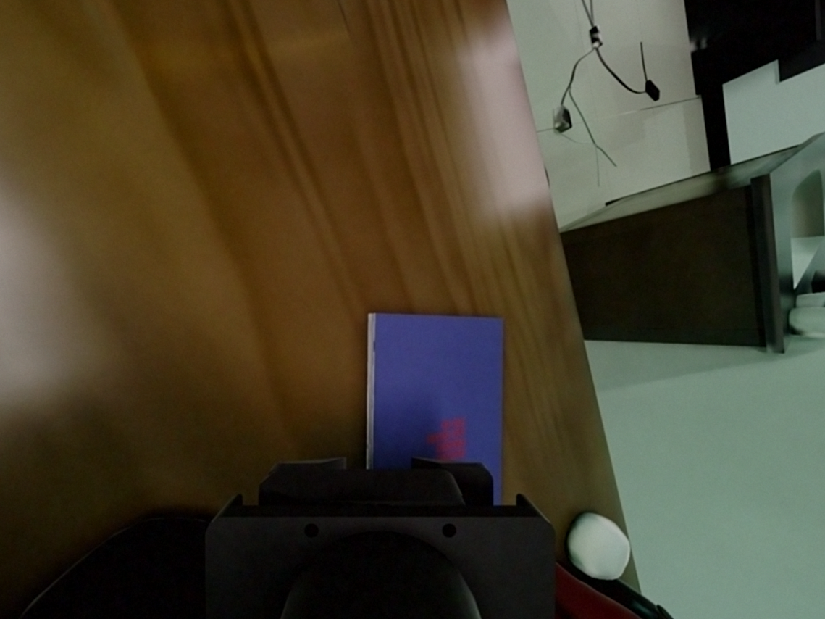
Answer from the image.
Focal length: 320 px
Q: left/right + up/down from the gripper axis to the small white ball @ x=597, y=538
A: right 24.6cm; down 15.2cm
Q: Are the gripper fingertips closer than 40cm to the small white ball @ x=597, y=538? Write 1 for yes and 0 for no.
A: 1
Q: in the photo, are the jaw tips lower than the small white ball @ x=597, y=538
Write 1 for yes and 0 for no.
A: 0
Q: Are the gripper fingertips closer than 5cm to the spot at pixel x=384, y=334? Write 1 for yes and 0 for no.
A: 0
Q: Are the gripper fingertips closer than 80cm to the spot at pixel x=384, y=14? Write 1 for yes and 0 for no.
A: 1
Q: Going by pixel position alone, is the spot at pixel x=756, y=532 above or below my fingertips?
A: below
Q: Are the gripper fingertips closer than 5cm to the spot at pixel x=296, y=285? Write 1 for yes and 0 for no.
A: 0
